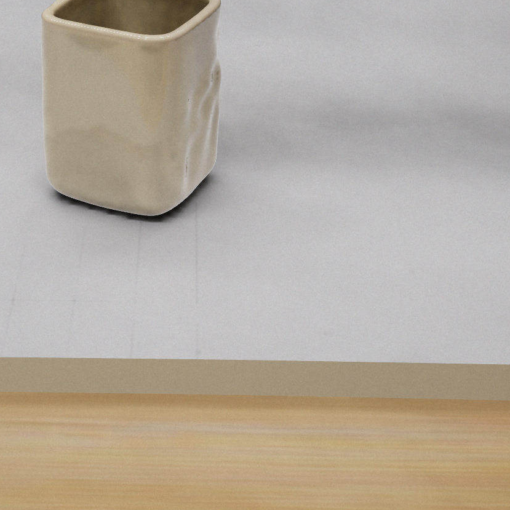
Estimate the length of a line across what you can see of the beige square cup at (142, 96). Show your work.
Actual span ≈ 9.8 cm
Opposite edges: (42, 96), (220, 96)
Apparent span = 220 - 42 = 178 px
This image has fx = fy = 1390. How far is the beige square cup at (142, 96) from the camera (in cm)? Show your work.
Distance = focal length * actual span / apparent span = 1390 * 9.8 / 178 = 76.5 cm
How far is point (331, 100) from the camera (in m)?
0.895
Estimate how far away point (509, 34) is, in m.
0.996
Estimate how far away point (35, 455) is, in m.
0.609
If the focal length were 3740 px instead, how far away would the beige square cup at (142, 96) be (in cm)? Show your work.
Distance = focal length * actual span / apparent span = 3740 * 9.8 / 178 = 205.9 cm
